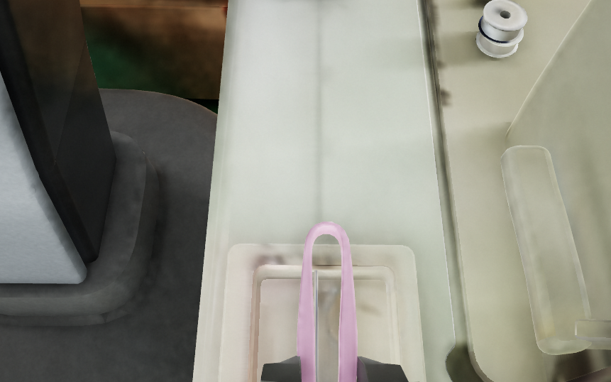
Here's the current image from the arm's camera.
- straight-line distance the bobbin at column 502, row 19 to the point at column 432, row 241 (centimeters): 14.0
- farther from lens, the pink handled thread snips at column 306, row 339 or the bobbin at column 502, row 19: bobbin
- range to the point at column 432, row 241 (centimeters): 28.2
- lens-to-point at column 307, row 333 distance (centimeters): 22.4
